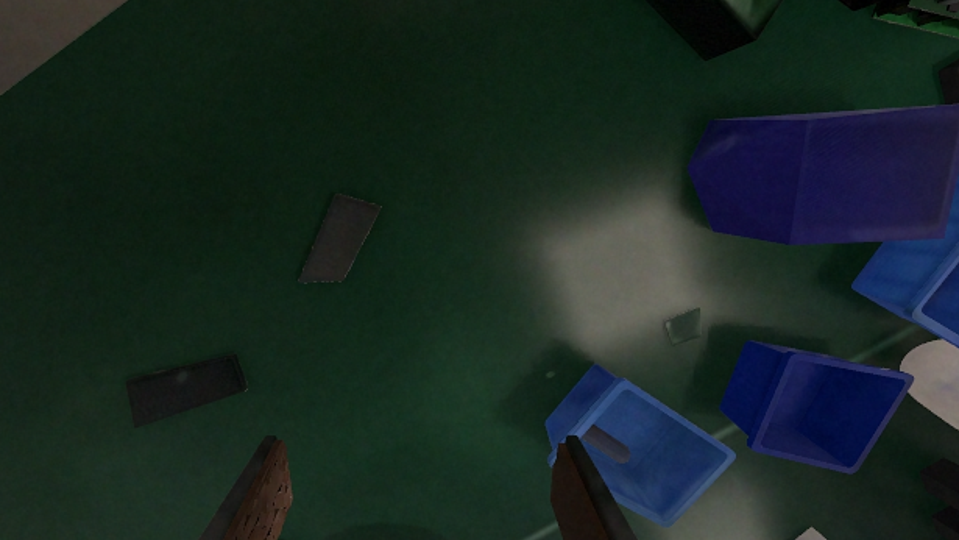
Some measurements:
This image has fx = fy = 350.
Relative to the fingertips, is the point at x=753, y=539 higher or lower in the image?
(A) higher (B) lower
B
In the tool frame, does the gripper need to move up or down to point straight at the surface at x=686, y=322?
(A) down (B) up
A
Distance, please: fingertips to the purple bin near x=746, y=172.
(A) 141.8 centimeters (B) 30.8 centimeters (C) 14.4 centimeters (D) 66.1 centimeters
B
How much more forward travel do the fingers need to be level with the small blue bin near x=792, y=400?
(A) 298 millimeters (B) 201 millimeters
B
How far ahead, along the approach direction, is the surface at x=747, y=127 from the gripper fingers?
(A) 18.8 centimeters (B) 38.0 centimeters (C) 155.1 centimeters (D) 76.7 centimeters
A
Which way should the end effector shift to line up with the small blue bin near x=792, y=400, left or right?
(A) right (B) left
A
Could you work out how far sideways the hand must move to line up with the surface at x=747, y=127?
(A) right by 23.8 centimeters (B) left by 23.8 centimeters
A
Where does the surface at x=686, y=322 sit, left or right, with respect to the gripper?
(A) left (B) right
B
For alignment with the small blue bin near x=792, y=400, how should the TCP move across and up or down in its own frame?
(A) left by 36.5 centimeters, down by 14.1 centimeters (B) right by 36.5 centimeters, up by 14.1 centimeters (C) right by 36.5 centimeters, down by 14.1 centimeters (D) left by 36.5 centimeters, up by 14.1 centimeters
C
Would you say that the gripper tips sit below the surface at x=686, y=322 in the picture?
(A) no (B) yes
B
